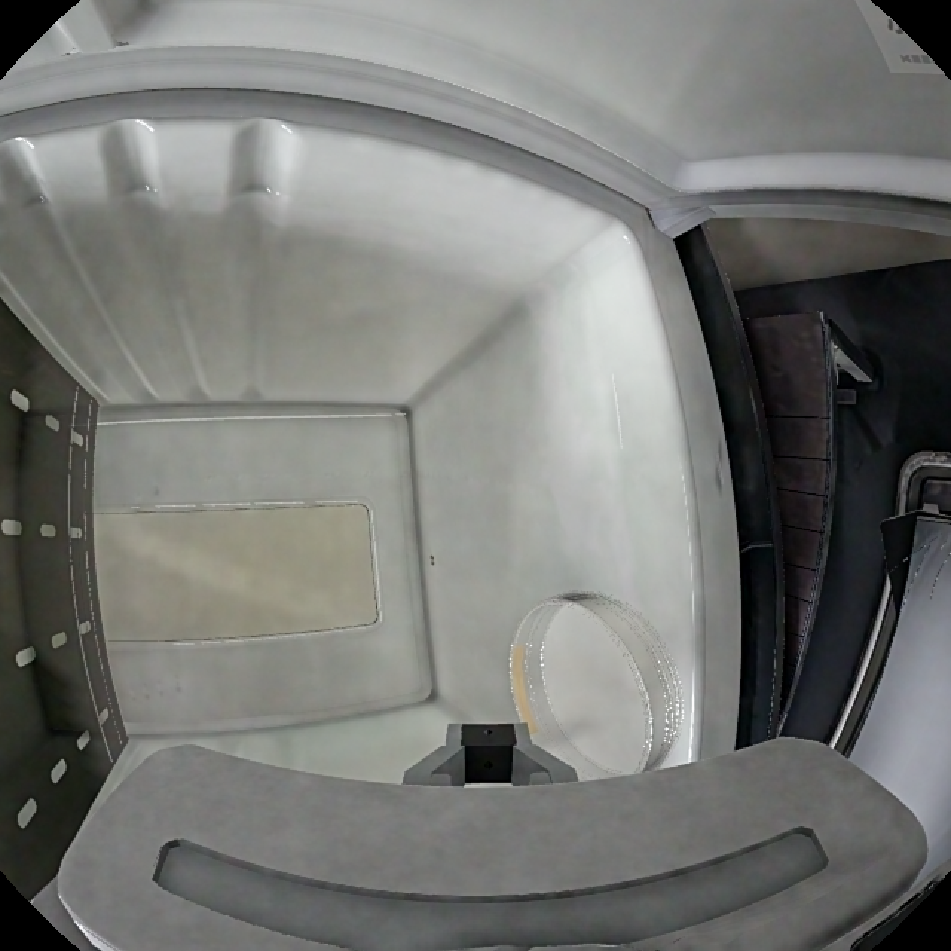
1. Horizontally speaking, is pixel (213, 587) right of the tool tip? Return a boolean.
False
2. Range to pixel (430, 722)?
About 11.6 inches
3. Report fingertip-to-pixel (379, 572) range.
About 8.6 inches
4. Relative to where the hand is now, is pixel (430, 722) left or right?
Left
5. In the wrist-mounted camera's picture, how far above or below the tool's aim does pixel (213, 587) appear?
0.5 inches up
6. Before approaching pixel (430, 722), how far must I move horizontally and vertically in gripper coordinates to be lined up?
1.6 inches left; 3.8 inches down
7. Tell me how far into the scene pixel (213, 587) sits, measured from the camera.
About 10.8 inches
